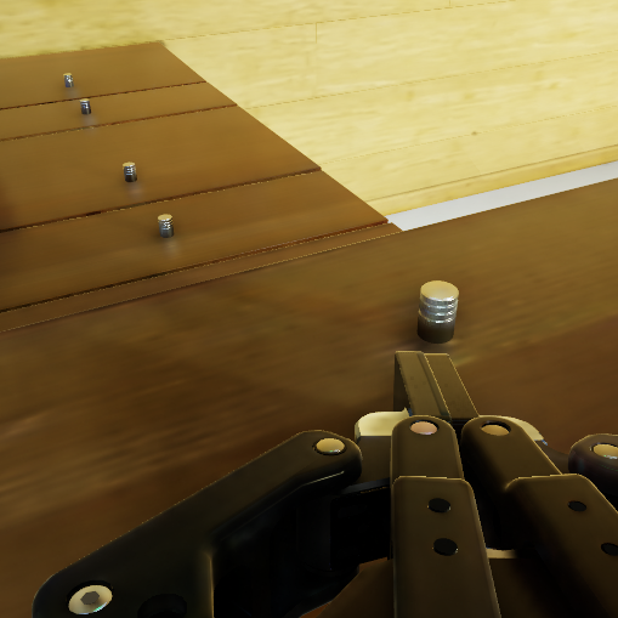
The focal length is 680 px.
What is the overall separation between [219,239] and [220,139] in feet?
0.763

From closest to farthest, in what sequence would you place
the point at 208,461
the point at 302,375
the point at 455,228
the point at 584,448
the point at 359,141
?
the point at 584,448, the point at 208,461, the point at 302,375, the point at 455,228, the point at 359,141

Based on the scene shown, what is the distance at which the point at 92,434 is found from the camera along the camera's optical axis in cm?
17.6

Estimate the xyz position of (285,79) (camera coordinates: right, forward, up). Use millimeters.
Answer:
(-43, 1258, 429)

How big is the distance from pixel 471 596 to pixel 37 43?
1.149 m

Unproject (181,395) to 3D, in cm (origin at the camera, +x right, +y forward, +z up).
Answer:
(-3.5, 18.8, -2.4)

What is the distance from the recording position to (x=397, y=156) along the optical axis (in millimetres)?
1463

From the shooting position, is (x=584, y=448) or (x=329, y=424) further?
(x=329, y=424)

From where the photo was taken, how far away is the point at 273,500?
0.106 metres

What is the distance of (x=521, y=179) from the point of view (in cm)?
164.6

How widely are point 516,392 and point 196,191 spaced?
0.476 meters

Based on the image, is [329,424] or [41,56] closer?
[329,424]

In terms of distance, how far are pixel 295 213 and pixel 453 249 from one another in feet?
1.104

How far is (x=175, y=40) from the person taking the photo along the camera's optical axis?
1.133 m

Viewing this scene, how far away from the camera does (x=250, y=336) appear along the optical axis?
210mm

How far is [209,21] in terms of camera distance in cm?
114.2

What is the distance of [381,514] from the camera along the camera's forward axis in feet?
0.393
